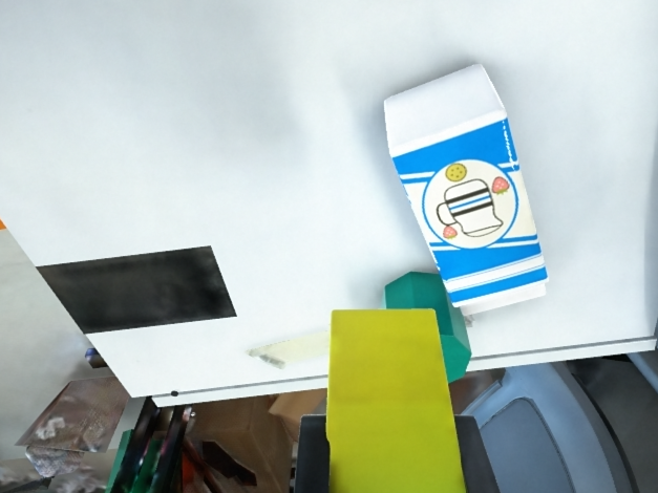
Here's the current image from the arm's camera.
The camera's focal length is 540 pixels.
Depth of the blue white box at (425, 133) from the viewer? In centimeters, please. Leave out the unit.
17.1
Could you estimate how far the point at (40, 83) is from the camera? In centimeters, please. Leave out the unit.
20.5
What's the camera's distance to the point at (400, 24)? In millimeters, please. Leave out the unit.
187
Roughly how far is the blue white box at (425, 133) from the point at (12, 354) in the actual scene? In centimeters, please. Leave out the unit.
177.5
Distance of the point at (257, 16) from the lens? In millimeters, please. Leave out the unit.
186
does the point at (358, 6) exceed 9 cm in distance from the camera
Yep
